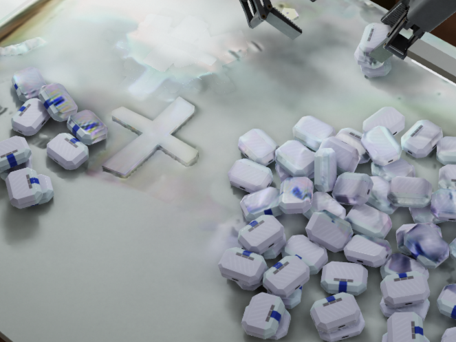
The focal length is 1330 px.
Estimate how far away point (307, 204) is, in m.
1.76
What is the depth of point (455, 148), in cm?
182.5
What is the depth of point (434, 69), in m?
1.27
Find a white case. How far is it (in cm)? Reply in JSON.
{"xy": [292, 157], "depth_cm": 180.4}
